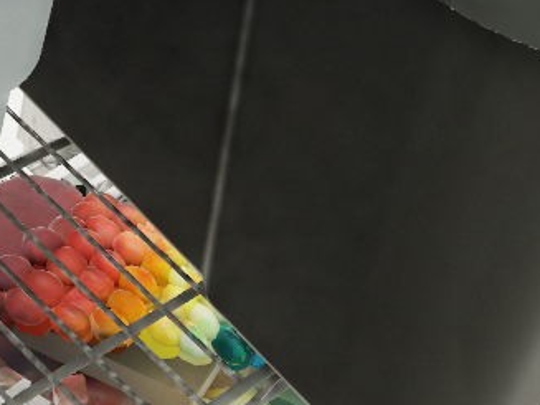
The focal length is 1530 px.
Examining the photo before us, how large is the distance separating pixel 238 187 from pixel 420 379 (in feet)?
0.336

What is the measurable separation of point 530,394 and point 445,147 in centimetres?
16.5

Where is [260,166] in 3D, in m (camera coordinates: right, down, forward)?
(-0.004, -0.014, 0.582)

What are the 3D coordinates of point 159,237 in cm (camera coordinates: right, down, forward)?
(-8.5, 2.7, 118.9)

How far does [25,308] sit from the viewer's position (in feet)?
3.735

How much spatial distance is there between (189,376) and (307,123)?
65.6cm

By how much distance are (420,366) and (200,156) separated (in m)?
0.126

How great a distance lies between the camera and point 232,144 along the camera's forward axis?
59.1 cm

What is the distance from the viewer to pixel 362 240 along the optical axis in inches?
21.73

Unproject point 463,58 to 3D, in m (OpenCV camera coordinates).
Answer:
(0.060, -0.045, 0.475)

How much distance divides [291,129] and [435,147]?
0.234ft

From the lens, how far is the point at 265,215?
594 millimetres

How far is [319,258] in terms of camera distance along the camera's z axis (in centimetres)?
57.8

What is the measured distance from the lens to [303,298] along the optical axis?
1.961ft

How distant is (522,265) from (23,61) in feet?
0.608

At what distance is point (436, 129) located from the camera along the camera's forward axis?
0.498 m

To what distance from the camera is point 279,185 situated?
577 mm

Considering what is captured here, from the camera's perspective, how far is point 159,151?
0.647 m
